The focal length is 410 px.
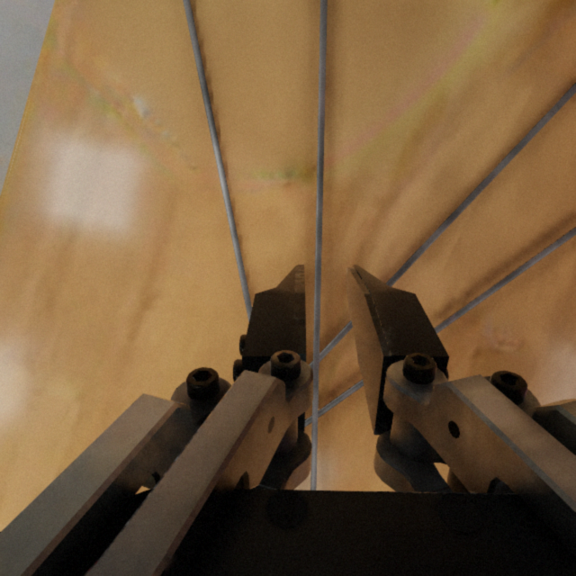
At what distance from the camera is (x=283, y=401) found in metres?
0.06

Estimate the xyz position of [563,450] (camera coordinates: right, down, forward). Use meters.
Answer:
(0.031, 0.018, 0.046)

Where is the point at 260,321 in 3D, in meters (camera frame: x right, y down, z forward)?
(-0.006, 0.007, 0.088)

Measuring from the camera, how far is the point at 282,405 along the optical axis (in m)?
0.06

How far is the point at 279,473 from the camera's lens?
71mm

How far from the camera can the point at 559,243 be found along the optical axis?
0.15 metres

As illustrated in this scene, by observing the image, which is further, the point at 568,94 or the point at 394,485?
the point at 568,94

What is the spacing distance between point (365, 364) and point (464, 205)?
0.09m

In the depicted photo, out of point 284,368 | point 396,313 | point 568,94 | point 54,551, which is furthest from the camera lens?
point 568,94

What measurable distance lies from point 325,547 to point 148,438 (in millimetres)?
23

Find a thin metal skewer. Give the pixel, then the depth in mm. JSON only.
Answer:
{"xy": [319, 200], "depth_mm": 154}

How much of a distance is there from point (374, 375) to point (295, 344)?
0.063ft

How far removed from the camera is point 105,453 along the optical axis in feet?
0.15

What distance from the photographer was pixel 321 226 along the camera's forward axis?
156 millimetres

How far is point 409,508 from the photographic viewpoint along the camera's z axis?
1.76 inches

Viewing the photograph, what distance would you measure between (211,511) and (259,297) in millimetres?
60

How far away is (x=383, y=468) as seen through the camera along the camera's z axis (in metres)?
0.07

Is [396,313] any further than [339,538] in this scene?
Yes
